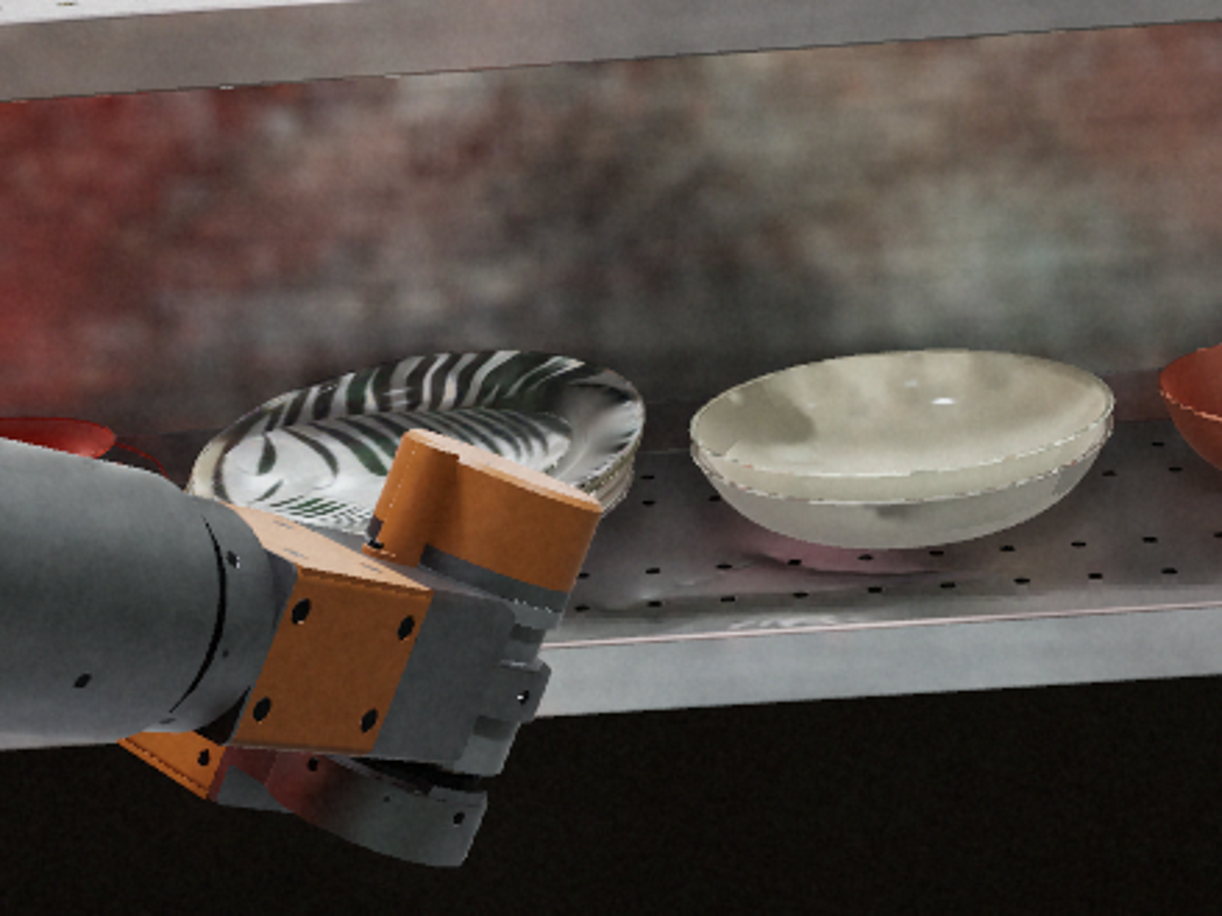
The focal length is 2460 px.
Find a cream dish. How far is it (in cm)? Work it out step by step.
Location: (797, 441)
Edge pixels: (691, 425), (1102, 425)
Size in pixels = 1102 - 691 = 411 px
Actual size ≈ 21.6 cm
Depth = focal length · actual size / size in pixels = 2460 · 21.6 / 411 = 129.3 cm
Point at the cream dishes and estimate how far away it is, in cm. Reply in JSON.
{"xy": [1011, 502], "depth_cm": 122.1}
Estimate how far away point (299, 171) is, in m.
1.404
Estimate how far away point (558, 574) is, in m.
0.700
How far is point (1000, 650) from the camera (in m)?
1.175
